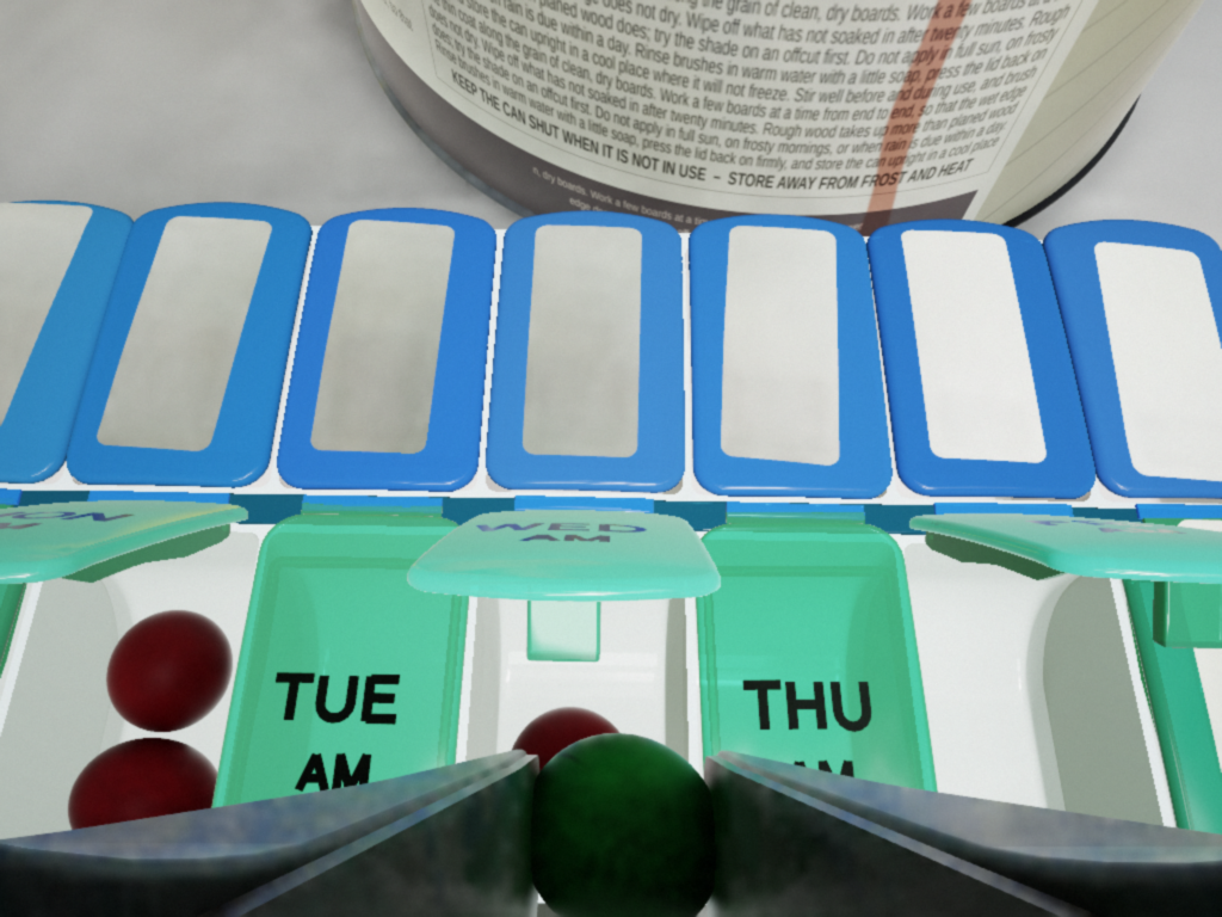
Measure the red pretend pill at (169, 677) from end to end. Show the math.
Physical size ≈ 1.6 cm
Edges: (169, 610), (169, 731)
Size in pixels = 731 − 610 = 121 px
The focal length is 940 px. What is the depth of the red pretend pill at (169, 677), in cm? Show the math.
Distance = focal length × physical size / size in pixels = 940 × 1.6 / 121 = 12.4 cm
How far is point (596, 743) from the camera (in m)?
0.082
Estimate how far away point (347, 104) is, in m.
0.183
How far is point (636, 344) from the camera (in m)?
0.124
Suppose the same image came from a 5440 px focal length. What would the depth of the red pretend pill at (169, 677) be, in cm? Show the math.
Distance = focal length × physical size / size in pixels = 5440 × 1.6 / 121 = 71.9 cm
